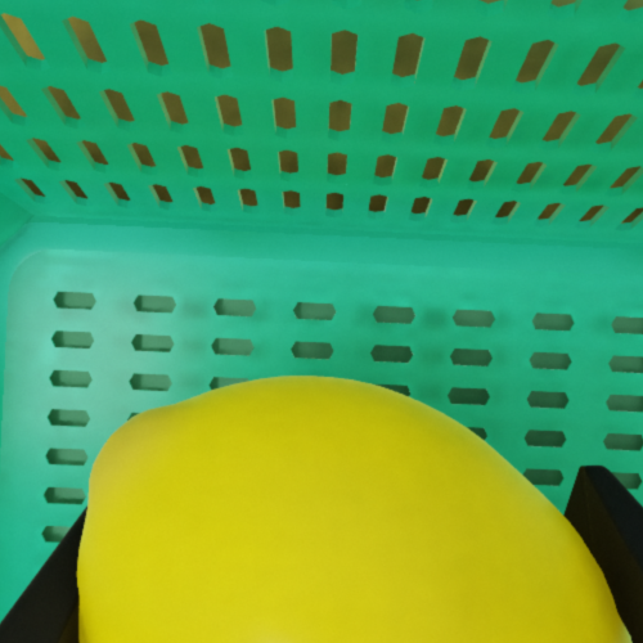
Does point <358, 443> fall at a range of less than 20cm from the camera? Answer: yes
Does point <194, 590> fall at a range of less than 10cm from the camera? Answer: yes
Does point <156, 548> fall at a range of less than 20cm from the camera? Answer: yes
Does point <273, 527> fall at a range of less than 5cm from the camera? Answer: no
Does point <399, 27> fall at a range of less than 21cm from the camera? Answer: yes
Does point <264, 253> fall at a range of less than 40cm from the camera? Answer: yes
